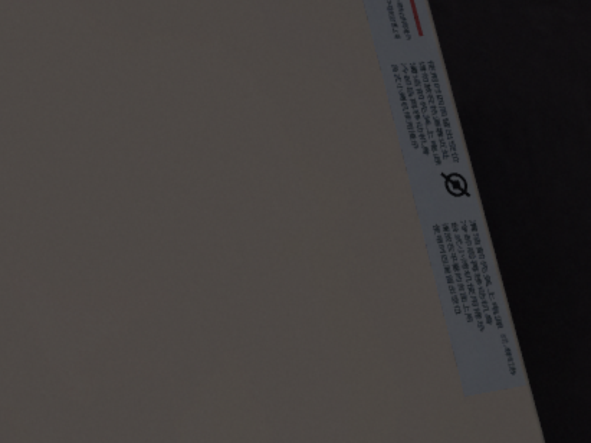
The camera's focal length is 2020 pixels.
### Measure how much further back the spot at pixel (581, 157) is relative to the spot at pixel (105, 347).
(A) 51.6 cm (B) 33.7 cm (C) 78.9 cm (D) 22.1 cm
B

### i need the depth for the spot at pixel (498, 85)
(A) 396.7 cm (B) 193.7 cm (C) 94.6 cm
C

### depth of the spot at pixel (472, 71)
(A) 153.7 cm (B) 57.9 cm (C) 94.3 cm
C

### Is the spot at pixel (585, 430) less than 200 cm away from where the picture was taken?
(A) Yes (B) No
A

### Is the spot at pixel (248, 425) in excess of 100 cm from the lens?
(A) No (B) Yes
A

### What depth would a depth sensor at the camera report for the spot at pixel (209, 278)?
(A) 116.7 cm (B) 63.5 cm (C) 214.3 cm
B

